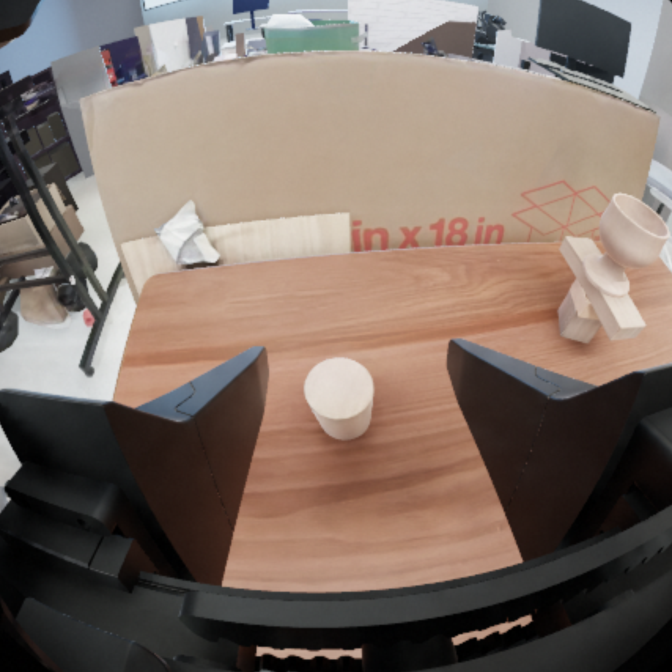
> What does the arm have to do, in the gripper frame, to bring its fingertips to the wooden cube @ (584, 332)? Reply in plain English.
The hand-frame displacement from the fingertips to the wooden cube @ (584, 332) is 190 millimeters to the right, 42 millimeters down and 103 millimeters forward.
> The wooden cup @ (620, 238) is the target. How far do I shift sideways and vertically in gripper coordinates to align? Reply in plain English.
The sideways and vertical offset from the gripper's axis to the wooden cup @ (620, 238) is 165 millimeters to the right and 39 millimeters up.
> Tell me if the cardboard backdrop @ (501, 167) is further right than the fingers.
yes
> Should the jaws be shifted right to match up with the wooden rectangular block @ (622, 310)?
yes
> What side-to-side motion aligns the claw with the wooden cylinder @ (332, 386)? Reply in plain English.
The lateral move that lines the hand up with the wooden cylinder @ (332, 386) is 8 millimeters to the left.
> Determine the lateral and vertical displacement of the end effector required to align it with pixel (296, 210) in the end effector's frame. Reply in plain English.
To point right at pixel (296, 210), I need to shift 37 millimeters to the left and 34 millimeters up.
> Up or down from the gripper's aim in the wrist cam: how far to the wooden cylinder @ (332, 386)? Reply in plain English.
To line the gripper up with the wooden cylinder @ (332, 386) in its own frame, it must move 32 millimeters down.
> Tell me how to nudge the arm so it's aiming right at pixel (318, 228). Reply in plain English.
The gripper is lined up with pixel (318, 228) once it moves 18 millimeters to the left and 17 millimeters up.
